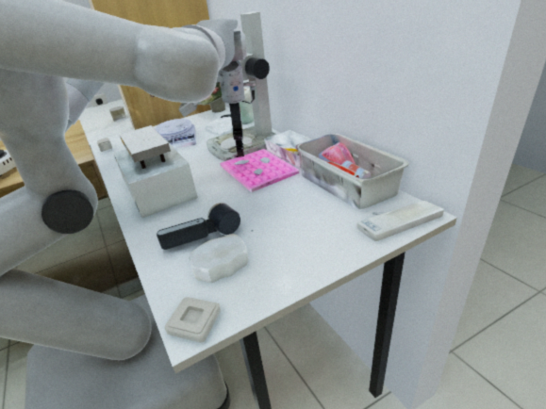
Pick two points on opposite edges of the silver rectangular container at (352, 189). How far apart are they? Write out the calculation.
Actual size ≈ 24.9 cm
Opposite edges: (299, 152), (398, 190)
Size in pixels = √((398 − 299)² + (190 − 152)²) = 106 px
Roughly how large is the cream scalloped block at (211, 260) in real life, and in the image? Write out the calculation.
Actual size ≈ 10.6 cm
Opposite edges: (191, 268), (246, 248)
Size in pixels = √((246 − 191)² + (268 − 248)²) = 59 px
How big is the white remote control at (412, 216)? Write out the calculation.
Actual size ≈ 16.8 cm
Opposite edges: (362, 233), (441, 207)
Size in pixels = √((441 − 362)² + (233 − 207)²) = 83 px
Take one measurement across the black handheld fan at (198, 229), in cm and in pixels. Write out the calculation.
Actual size ≈ 17.2 cm
Opposite edges: (161, 247), (237, 212)
Size in pixels = √((237 − 161)² + (247 − 212)²) = 84 px
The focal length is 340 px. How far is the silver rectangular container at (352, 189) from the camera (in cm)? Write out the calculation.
Distance from the camera = focal length × actual size / size in pixels = 340 × 24.9 / 106 = 79.9 cm
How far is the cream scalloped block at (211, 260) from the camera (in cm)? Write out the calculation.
Distance from the camera = focal length × actual size / size in pixels = 340 × 10.6 / 59 = 61.1 cm
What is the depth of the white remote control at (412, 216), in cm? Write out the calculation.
Distance from the camera = focal length × actual size / size in pixels = 340 × 16.8 / 83 = 68.8 cm
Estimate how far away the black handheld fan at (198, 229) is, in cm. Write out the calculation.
Distance from the camera = focal length × actual size / size in pixels = 340 × 17.2 / 84 = 69.6 cm
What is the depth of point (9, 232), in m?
0.733
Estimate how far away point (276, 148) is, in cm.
100.2
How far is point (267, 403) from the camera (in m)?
0.845
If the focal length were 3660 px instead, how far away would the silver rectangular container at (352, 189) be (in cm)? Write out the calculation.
Distance from the camera = focal length × actual size / size in pixels = 3660 × 24.9 / 106 = 859.8 cm
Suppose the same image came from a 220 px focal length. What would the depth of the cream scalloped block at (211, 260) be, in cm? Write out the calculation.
Distance from the camera = focal length × actual size / size in pixels = 220 × 10.6 / 59 = 39.5 cm
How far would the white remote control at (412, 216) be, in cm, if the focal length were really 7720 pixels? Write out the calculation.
Distance from the camera = focal length × actual size / size in pixels = 7720 × 16.8 / 83 = 1562.6 cm
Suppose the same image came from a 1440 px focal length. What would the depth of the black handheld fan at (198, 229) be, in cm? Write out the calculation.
Distance from the camera = focal length × actual size / size in pixels = 1440 × 17.2 / 84 = 294.9 cm
